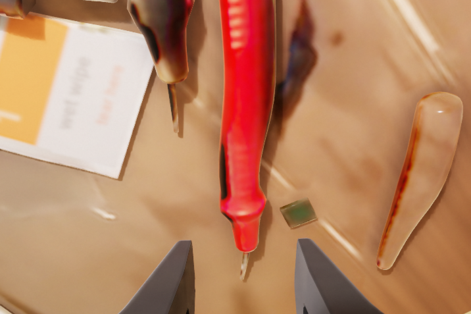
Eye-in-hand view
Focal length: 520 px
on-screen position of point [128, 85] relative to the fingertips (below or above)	above
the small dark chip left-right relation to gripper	right
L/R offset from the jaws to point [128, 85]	left: 2.8 centimeters
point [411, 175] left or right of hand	right
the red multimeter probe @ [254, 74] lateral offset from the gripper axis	right: 0.3 centimeters
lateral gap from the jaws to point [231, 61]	left: 0.2 centimeters
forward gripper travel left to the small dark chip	3.4 centimeters
